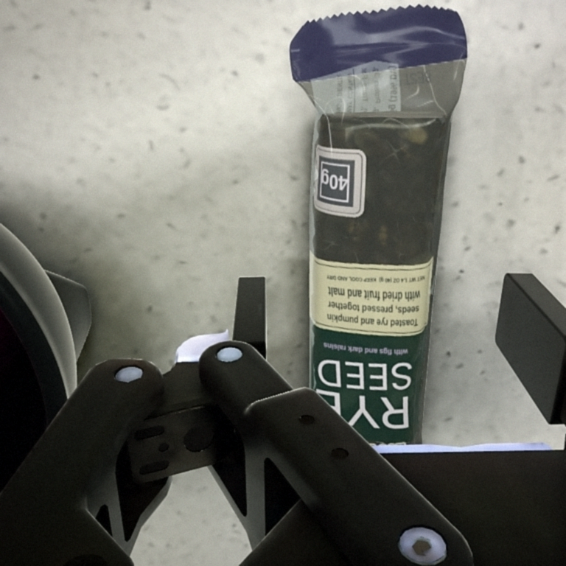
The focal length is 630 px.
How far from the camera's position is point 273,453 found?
3.67 inches

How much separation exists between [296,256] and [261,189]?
0.02m

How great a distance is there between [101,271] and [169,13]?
0.08 m

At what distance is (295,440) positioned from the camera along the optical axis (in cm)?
9.0

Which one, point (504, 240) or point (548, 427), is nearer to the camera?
point (504, 240)

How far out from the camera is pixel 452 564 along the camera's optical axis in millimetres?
71

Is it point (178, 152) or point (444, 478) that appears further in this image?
point (178, 152)

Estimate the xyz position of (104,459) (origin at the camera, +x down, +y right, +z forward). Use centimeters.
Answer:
(2.6, -2.7, 9.5)

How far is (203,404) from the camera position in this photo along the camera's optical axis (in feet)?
0.38

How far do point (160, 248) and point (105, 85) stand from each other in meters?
0.05

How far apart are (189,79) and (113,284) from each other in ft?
0.24

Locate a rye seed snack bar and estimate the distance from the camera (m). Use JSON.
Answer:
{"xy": [374, 332], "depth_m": 0.189}

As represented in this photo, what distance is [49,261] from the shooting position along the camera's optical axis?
0.687 ft

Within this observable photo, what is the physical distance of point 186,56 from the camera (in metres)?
0.18

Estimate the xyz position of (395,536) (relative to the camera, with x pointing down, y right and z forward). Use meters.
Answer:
(0.030, 0.013, 0.074)

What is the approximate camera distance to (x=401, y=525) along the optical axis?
2.97 inches

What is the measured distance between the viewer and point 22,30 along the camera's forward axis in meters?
0.18

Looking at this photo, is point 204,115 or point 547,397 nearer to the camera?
point 547,397
